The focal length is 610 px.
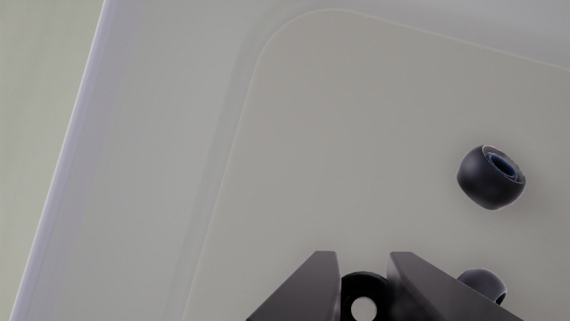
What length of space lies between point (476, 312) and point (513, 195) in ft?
0.143

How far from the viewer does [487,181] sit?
115 millimetres

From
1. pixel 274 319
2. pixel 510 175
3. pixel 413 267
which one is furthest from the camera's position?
pixel 510 175

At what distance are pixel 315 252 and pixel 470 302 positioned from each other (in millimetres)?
31

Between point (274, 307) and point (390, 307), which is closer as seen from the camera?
point (274, 307)

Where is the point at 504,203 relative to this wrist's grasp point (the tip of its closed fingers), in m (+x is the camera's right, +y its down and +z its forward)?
(0.029, -0.013, 0.006)

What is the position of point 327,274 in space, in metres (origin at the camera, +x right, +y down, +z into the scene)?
(0.007, 0.018, 0.094)

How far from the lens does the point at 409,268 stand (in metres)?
0.097

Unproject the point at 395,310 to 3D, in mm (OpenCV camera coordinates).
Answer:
(18, 24, 98)

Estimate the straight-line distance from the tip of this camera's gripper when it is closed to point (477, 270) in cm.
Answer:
2.4

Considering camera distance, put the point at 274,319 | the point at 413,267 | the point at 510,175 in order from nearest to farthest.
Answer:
the point at 274,319 < the point at 413,267 < the point at 510,175

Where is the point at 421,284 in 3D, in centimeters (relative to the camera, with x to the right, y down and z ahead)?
(2.0, 1.8, 8.9)

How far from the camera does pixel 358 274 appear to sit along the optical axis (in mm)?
108

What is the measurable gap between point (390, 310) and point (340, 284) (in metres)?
0.018

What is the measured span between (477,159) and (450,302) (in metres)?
0.043

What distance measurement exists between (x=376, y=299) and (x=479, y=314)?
30mm

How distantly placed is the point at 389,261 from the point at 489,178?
1.04 inches

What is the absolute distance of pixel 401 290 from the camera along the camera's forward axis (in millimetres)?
94

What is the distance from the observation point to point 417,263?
10.0cm

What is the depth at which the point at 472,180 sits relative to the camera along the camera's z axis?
0.117m

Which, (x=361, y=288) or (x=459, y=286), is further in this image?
(x=361, y=288)

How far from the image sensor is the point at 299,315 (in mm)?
78

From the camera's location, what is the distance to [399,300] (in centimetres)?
9.5

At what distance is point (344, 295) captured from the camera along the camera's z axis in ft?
0.370

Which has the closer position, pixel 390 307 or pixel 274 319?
pixel 274 319
